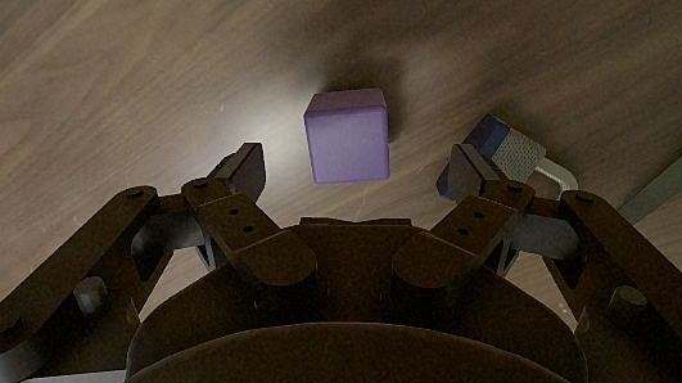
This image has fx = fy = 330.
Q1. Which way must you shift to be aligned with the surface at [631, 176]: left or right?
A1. Right

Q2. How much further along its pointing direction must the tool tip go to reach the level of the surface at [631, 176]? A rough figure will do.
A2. 5 cm

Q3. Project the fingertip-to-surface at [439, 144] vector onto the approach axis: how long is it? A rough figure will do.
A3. 5 cm

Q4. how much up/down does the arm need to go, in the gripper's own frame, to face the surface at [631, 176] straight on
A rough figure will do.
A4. Down: 4 cm

